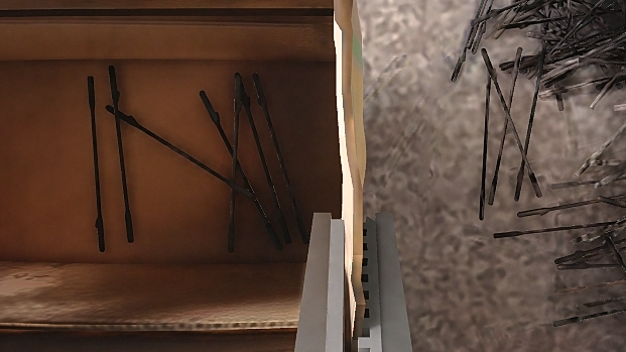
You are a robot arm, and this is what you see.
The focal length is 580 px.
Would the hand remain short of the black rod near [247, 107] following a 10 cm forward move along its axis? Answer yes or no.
Yes.
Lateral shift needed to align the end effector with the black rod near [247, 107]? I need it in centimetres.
6.9 cm left.
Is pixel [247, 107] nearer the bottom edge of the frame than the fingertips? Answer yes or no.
No.
